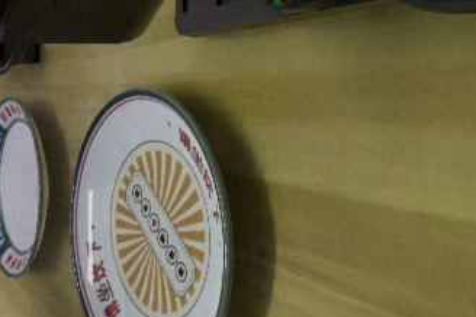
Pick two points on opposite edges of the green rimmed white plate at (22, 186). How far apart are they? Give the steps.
Actual size ≈ 18.1 cm
Opposite edges: (15, 97), (15, 278)
Size in the image = 278 − 97 = 181 px
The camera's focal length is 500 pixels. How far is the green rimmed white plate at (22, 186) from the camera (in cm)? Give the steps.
Distance = focal length × actual size / size in the image = 500 × 18.1 / 181 = 50.0 cm
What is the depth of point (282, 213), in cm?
25.4
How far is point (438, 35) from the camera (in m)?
0.19
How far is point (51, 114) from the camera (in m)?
0.50
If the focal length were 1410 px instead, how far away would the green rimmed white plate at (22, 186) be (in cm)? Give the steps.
Distance = focal length × actual size / size in the image = 1410 × 18.1 / 181 = 141.0 cm
